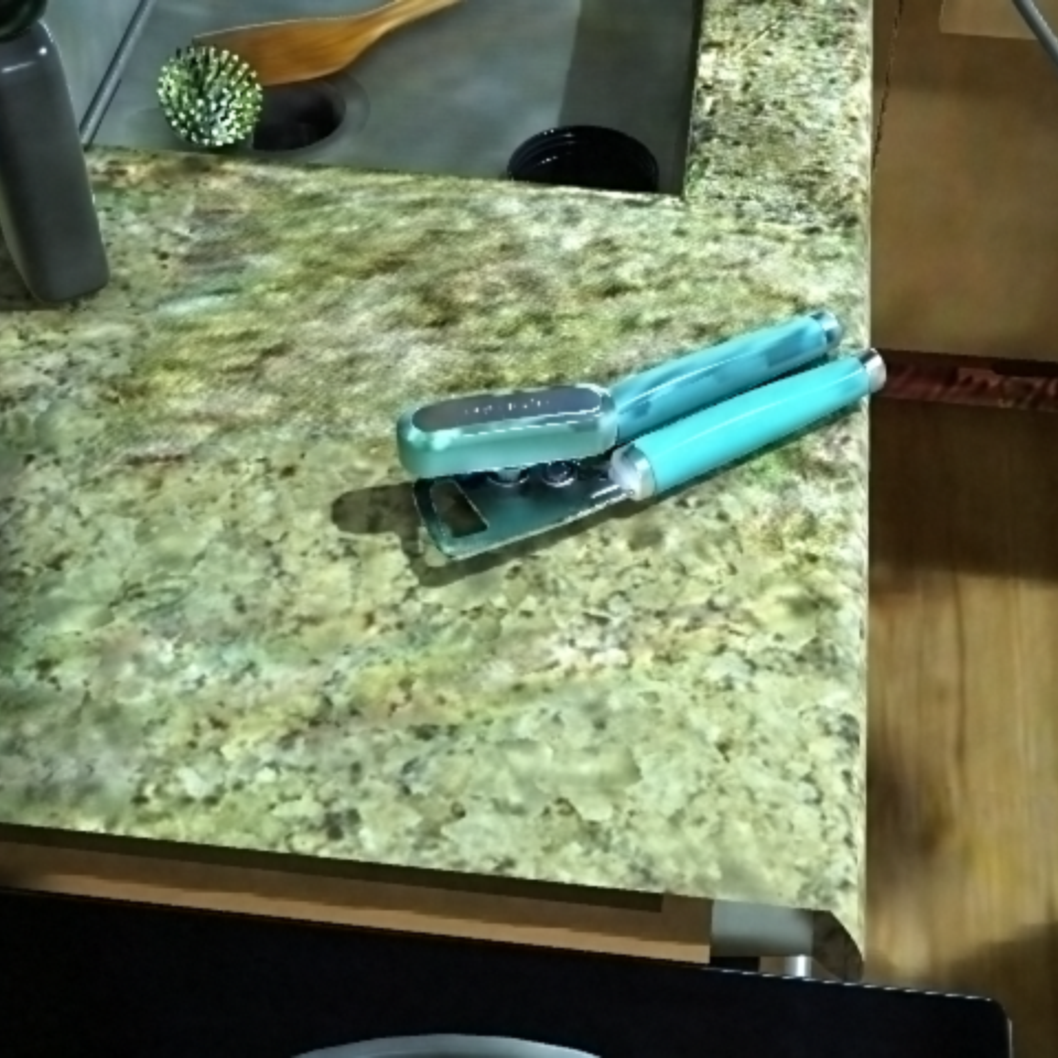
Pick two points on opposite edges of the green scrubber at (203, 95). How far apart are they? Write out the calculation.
Physical size ≈ 6.4 cm
Edges: (159, 95), (261, 95)
Apparent size = 261 - 159 = 102 px
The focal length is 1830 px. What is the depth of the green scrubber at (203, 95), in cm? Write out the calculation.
Distance from the camera = focal length · physical size / apparent size = 1830 · 6.4 / 102 = 114.8 cm
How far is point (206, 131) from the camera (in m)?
1.15
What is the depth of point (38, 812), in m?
0.65
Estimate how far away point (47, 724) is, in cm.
67.6
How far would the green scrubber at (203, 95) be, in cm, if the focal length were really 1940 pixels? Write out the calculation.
Distance from the camera = focal length · physical size / apparent size = 1940 · 6.4 / 102 = 121.7 cm
